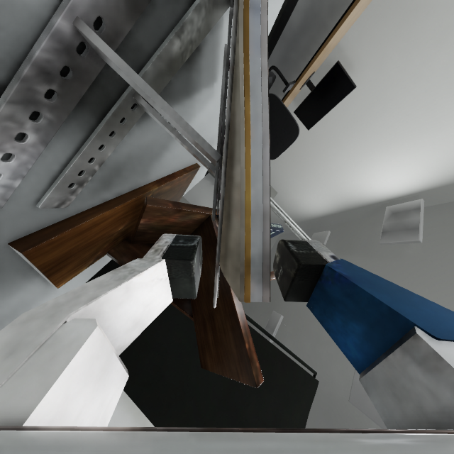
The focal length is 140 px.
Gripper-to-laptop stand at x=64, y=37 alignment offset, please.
8 centimeters left; 8 centimeters up
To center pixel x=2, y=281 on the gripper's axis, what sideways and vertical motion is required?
23 centimeters left; 8 centimeters down
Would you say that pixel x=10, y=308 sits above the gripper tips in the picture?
no
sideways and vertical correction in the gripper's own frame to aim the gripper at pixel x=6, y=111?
11 centimeters left; 5 centimeters up
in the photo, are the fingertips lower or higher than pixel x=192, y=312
higher
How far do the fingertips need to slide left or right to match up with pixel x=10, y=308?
29 centimeters left
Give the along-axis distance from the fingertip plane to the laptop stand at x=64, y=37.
4 centimeters
